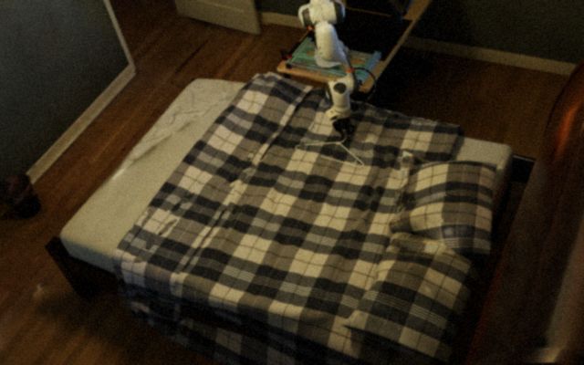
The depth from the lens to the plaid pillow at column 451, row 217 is 9.6 feet.
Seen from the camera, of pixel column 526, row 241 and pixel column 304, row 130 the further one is pixel column 304, row 130.
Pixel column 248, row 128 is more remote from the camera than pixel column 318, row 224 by 1.6 feet.
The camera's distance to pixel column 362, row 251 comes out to 10.2 feet.
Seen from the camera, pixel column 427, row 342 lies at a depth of 8.6 feet.
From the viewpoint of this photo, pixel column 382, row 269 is 9.5 feet away.
